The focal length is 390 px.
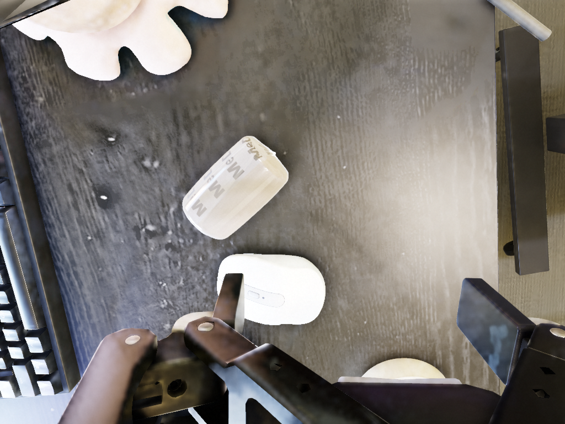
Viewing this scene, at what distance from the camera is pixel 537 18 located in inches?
36.74

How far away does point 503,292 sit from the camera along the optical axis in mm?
1127

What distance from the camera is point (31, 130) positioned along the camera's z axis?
344 mm

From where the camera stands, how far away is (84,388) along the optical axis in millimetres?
85

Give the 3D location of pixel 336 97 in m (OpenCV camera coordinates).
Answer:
(0.044, -0.093, 0.320)

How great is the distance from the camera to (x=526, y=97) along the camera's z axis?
35.05 inches

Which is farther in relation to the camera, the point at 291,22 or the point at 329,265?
the point at 329,265

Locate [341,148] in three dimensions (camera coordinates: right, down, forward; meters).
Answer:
(0.049, -0.054, 0.330)

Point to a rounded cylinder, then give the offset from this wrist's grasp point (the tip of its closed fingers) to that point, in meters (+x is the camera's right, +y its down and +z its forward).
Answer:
(249, 169), offset (-0.052, -0.061, 0.121)

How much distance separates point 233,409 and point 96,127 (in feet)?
1.025

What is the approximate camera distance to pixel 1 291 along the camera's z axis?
350mm

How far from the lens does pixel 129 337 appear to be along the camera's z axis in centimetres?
10.4

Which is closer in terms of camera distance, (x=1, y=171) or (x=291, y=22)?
(x=291, y=22)

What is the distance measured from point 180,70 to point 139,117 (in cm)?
5.4

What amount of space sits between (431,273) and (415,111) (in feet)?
0.475

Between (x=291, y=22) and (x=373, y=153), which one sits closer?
(x=291, y=22)

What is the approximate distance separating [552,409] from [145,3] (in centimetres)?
30.9

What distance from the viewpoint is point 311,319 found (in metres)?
0.352

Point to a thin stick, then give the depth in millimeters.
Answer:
(524, 22), 289 millimeters
